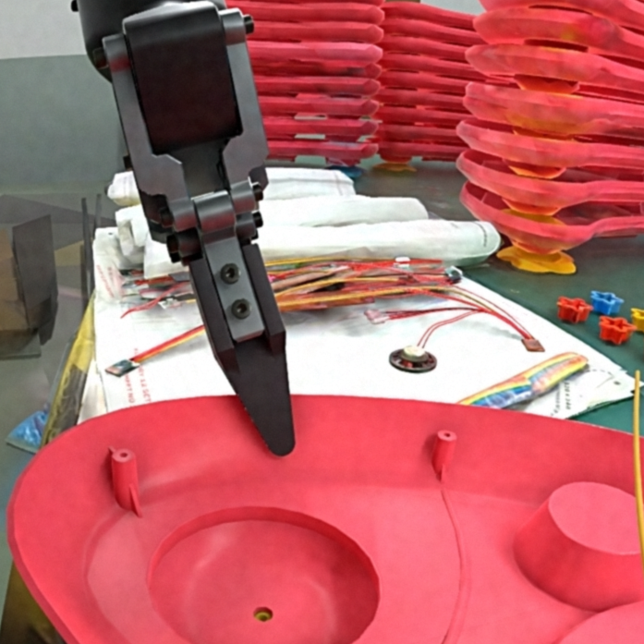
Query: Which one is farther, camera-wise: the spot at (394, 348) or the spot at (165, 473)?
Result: the spot at (394, 348)
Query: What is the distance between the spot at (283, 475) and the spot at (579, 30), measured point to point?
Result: 41.9 centimetres
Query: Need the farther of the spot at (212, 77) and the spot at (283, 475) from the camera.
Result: the spot at (283, 475)
